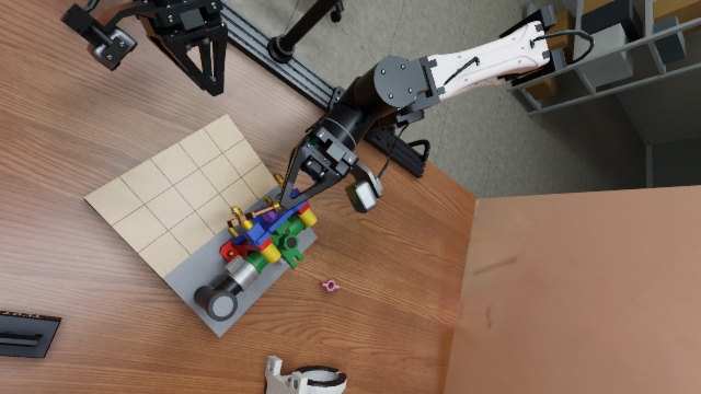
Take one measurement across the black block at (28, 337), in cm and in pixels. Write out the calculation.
True span ≈ 5.4 cm
Opposite edges: (26, 357), (31, 314)
Span in the image = √((31 − 26)² + (357 − 314)²) = 43 px
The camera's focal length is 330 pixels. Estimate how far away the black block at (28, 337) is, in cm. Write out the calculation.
Distance = focal length × true span / span in the image = 330 × 5.4 / 43 = 41.4 cm
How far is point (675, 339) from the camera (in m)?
0.666
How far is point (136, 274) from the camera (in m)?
0.524
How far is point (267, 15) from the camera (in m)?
1.537
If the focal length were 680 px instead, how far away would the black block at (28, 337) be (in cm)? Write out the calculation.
Distance = focal length × true span / span in the image = 680 × 5.4 / 43 = 85.4 cm
